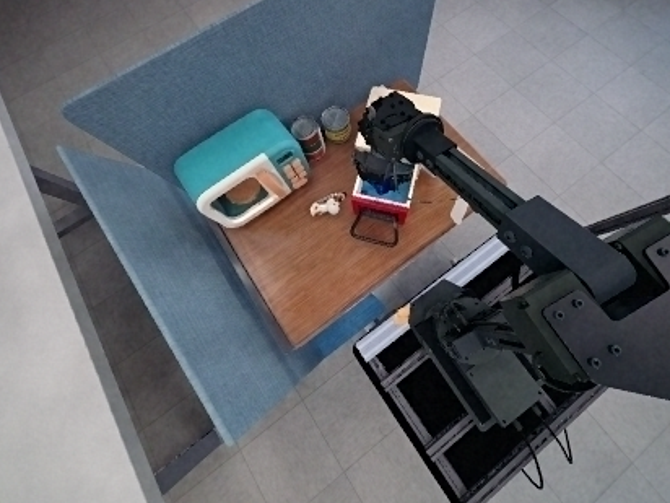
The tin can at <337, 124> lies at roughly 559 mm from the camera.
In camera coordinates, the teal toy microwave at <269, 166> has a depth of 479 mm.
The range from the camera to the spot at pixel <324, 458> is 1082 mm.
